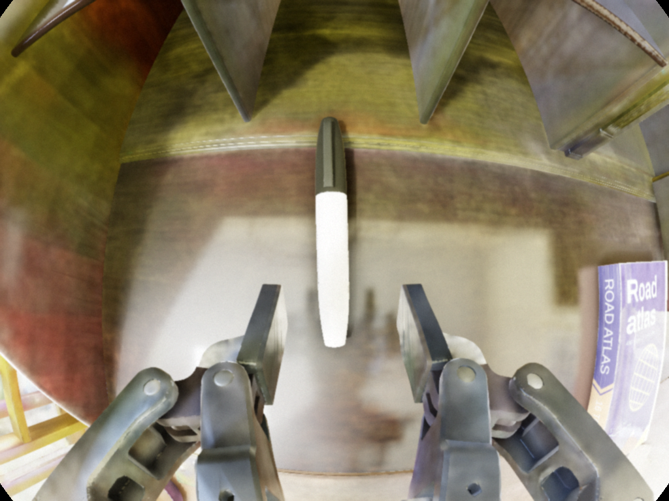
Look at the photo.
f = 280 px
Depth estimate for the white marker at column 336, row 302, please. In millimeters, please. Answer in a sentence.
Relative to the camera, the white marker at column 336, row 302 sits at a depth of 146 millimeters.
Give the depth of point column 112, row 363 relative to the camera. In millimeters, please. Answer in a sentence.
The estimated depth of point column 112, row 363 from the camera is 157 millimeters.
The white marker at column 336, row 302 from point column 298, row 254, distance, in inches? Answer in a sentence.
In the real scene, the white marker at column 336, row 302 and point column 298, row 254 are separated by 1.6 inches, point to point.
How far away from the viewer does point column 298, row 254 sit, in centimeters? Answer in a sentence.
Point column 298, row 254 lies at roughly 16.7 centimeters from the camera.
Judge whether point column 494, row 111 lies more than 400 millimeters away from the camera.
Nope
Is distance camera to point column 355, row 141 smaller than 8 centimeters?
Nope
